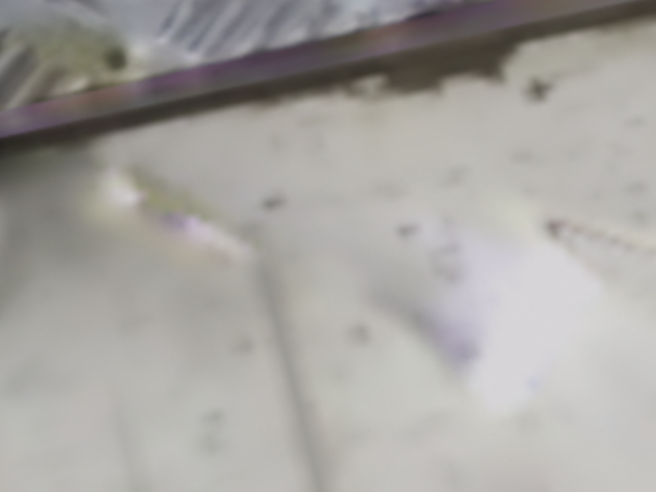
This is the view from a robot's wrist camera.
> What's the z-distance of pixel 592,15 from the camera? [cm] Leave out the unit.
42.2
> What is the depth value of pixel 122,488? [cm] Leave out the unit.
36.9
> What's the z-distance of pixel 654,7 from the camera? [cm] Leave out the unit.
42.3
